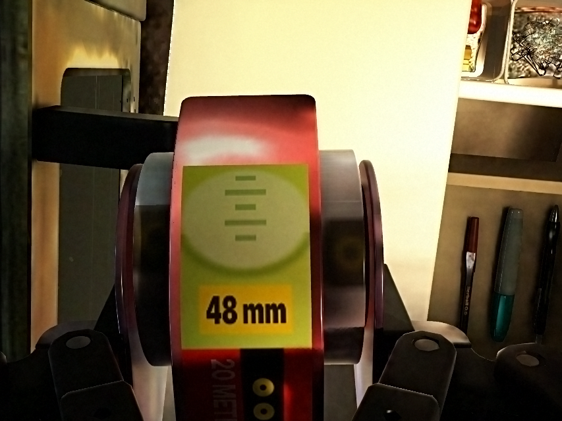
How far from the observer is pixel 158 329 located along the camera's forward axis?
147 millimetres

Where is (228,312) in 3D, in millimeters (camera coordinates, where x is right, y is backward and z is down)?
(-10, -132, 19)

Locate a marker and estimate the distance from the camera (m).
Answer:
(503, 281), 0.695 m

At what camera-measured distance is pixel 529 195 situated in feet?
2.28

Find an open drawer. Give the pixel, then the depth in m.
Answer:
(506, 90), 0.527 m

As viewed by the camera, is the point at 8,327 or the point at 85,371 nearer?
the point at 85,371

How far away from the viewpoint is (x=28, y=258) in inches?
8.74

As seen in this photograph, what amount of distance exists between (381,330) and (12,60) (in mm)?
139

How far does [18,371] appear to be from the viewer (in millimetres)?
137

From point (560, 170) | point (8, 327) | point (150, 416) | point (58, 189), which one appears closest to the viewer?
point (150, 416)

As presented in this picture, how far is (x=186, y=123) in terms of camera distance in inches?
5.77

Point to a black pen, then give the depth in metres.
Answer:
(555, 226), 0.686 metres

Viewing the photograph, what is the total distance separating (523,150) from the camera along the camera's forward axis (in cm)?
140.1

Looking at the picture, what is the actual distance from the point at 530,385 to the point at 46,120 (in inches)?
6.39

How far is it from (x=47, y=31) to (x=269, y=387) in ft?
0.48

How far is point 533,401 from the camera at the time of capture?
125mm

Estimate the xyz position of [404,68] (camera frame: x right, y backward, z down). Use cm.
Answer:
(8.0, -45.6, -9.3)

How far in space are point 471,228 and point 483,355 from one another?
0.14 meters

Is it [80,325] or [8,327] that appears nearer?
[80,325]

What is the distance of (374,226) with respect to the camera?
144 millimetres
